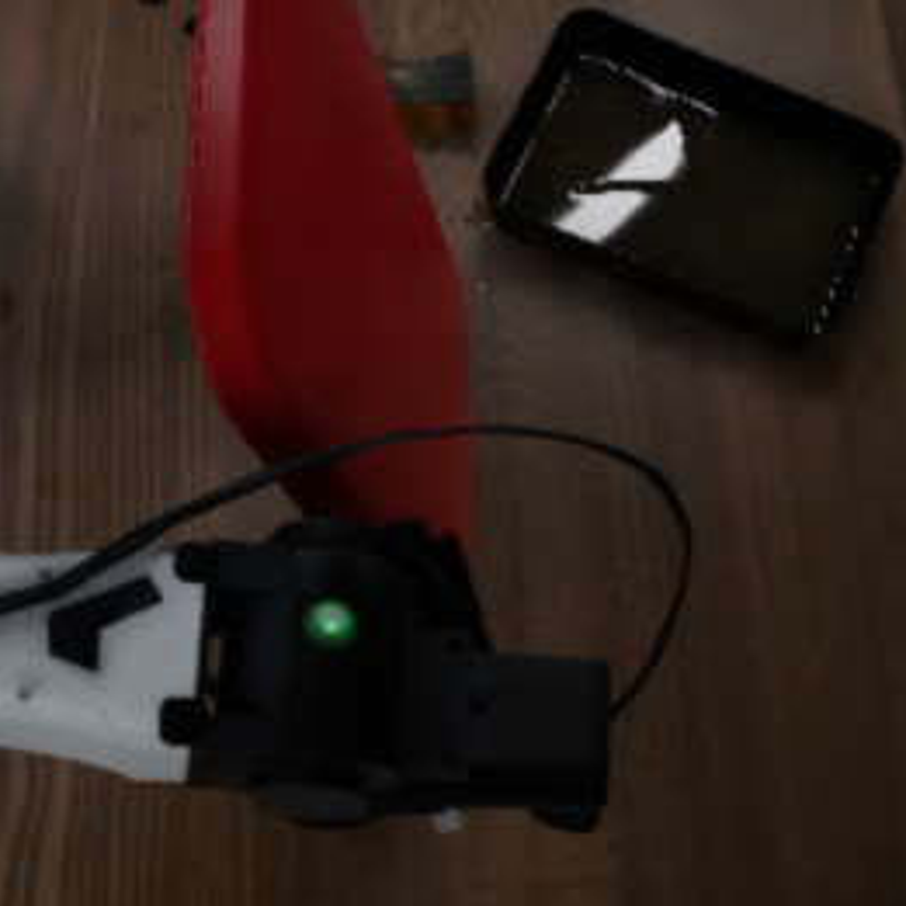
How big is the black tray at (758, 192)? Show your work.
True span: about 27.1 cm
Opposite edges: (517, 107), (867, 254)
Span in pixels = sqrt((867 - 517)^2 + (254 - 107)^2) = 380 px
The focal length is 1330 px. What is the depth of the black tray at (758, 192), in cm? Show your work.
Depth = focal length * true span / span in pixels = 1330 * 27.1 / 380 = 94.8 cm
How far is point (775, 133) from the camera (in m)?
0.990
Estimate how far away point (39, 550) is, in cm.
83.0
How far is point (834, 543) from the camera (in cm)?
90.0
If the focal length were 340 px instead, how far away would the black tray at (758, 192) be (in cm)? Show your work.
Depth = focal length * true span / span in pixels = 340 * 27.1 / 380 = 24.2 cm
